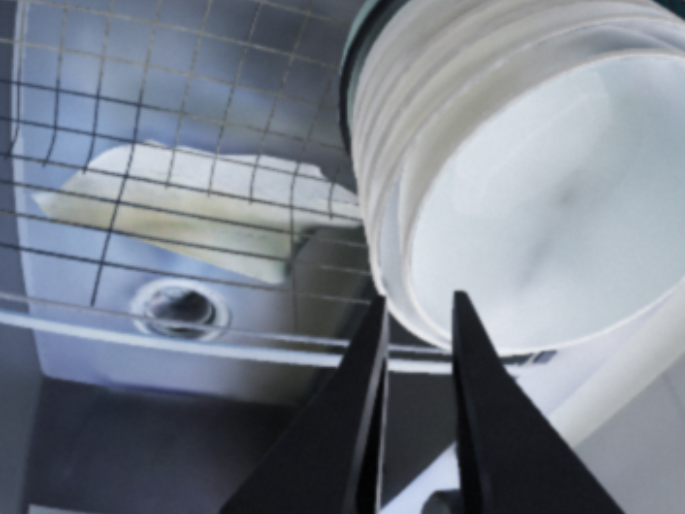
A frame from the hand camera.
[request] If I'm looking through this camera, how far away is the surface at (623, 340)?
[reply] Depth: 282 mm.
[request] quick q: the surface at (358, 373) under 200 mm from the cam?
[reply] yes
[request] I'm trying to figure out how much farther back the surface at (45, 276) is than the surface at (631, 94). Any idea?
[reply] 310 mm behind.
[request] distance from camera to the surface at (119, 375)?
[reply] The surface at (119, 375) sits about 592 mm away.
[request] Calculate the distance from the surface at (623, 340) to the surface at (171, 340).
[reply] Estimated: 254 mm.
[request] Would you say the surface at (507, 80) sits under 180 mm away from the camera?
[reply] yes
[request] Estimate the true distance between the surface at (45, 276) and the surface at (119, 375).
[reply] My estimate is 178 mm.
